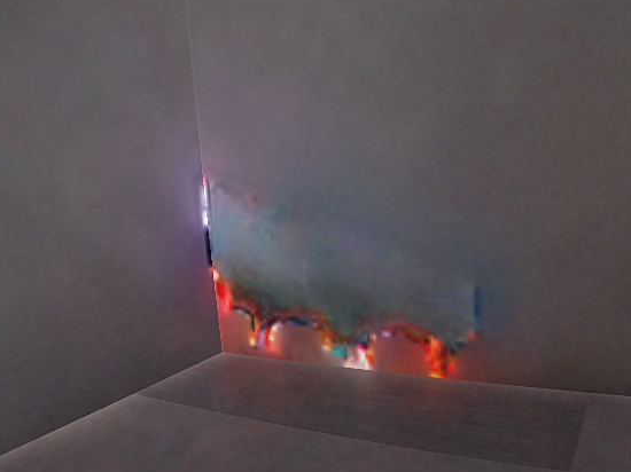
distance camera to the surface at column 543, row 421:
53.7 centimetres.
sensor-to-surface at column 243, row 199 distance:
79.1 centimetres.
measured distance the surface at column 219, row 75 to the surface at column 92, row 408:
46.7 centimetres.
